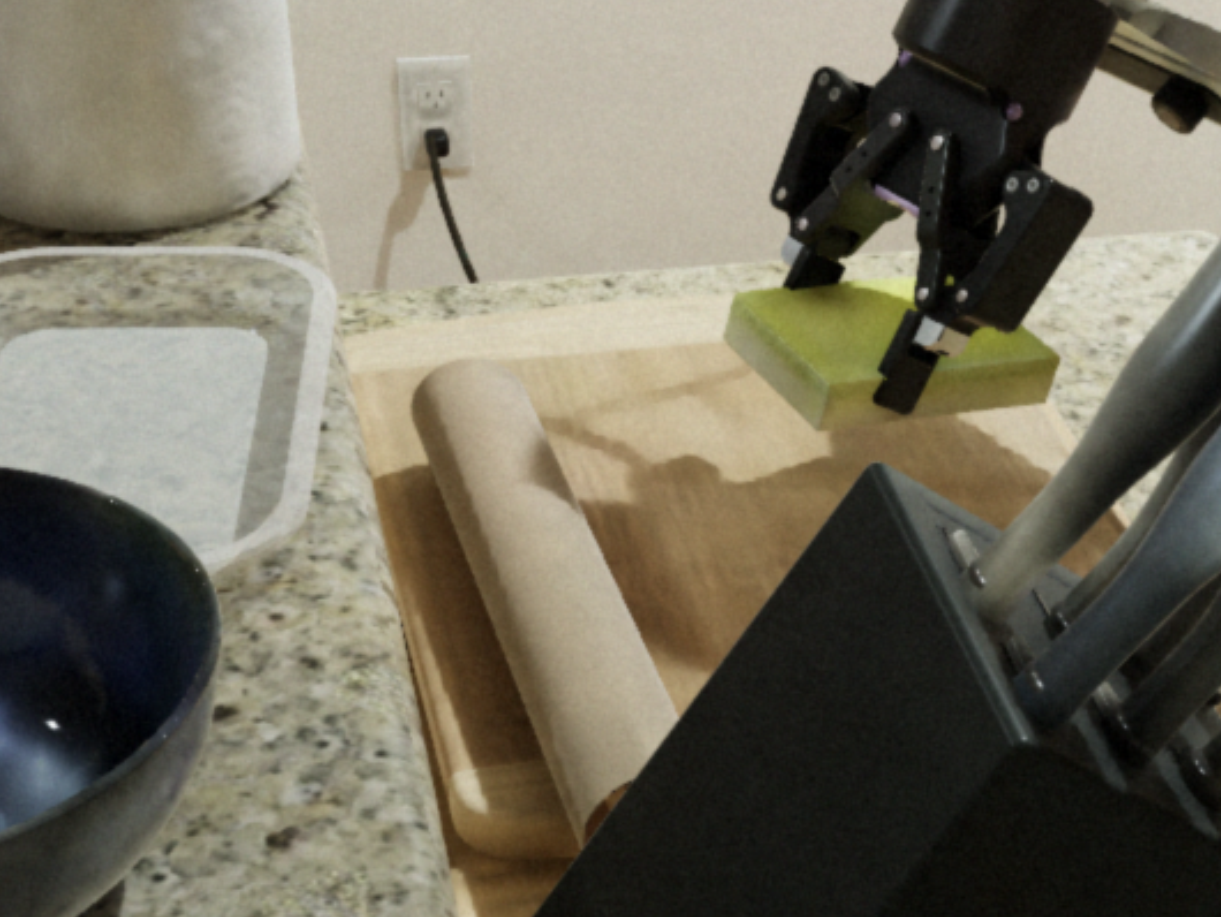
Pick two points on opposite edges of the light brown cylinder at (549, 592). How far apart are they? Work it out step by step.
Physical span ~ 4.4 cm
Edges: (491, 615), (608, 569)
Apparent span = sqrt((608 - 491)**2 + (615 - 569)**2) = 126 px
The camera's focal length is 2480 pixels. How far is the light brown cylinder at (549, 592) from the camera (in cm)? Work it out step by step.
Depth = focal length * physical span / apparent span = 2480 * 4.4 / 126 = 86.6 cm
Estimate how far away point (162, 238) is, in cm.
96.8
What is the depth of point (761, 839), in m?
0.62
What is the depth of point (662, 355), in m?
1.08
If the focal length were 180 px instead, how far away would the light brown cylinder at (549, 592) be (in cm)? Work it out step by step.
Depth = focal length * physical span / apparent span = 180 * 4.4 / 126 = 6.3 cm
